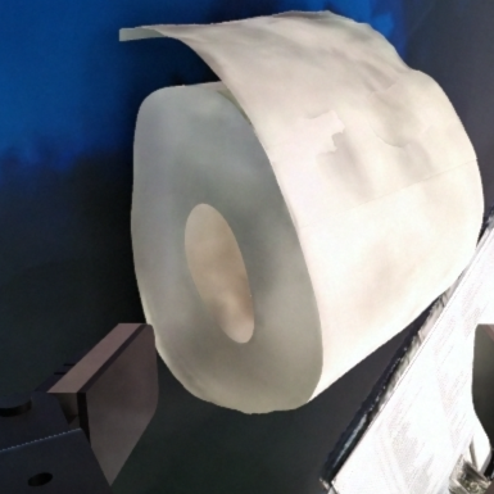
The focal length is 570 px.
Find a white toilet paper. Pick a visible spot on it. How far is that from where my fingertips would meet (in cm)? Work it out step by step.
Where the fingertips would meet: at (314, 359), depth ≈ 13.6 cm
White toilet paper: at (334, 176), depth ≈ 17.0 cm
Forward = object depth − fingertip depth = 17.0 − 13.6 = 3.4 cm
Right of the fingertips ≈ 0.5 cm
Down from the fingertips ≈ -4.8 cm
Distance = √(forward² + right² + down²) = √(3.4² + 0.5² + (-4.8)²) = 5.9 cm
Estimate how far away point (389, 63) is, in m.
0.222
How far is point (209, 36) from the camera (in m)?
0.173
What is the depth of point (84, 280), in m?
0.202
